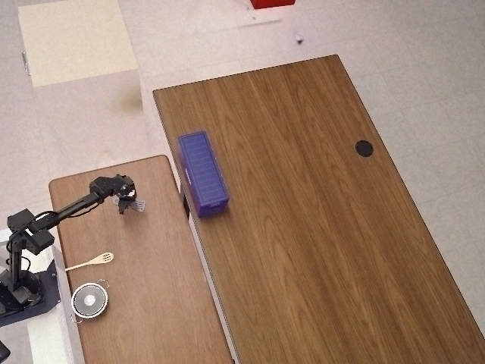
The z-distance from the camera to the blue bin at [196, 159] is 4 ft.
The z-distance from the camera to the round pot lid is 4 ft.
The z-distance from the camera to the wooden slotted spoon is 4 ft.
